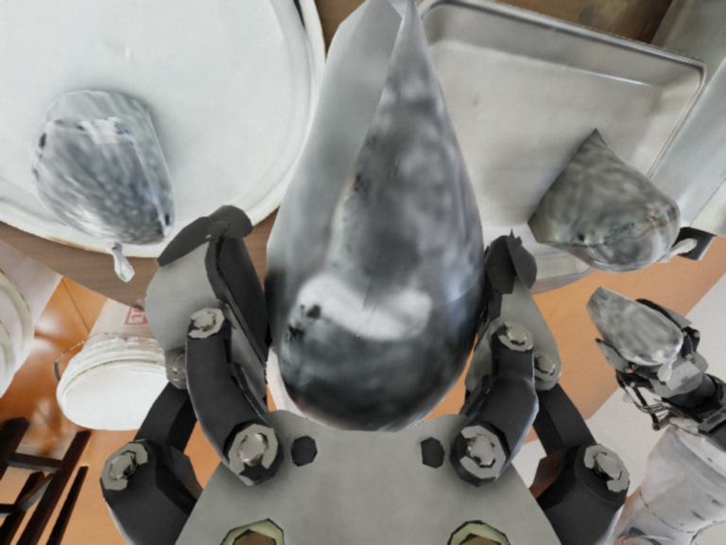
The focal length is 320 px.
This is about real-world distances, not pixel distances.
Straight-line distance, the point at column 440, row 199 to the point at column 384, row 422? I'd say 2.6 inches.
Can you tell me which is farther away, the point at column 440, row 199 or the point at column 248, row 37? That would be the point at column 248, row 37.
Which is at a greater distance from the camera, the point at column 629, row 205 or the point at column 371, row 285? Probably the point at column 629, row 205.
Relative to the camera, is the point at column 146, row 237 farther off than the point at column 384, row 422? Yes or no? yes
I'd like to know the distance between the point at column 248, row 37 and the point at column 629, row 205. Looks like 13.4 inches.
Between the point at column 146, row 237 and the point at column 204, row 279, what's the distance? About 8.5 inches apart.
Estimate the camera's range to the point at column 204, row 279. 3.2 inches or so.
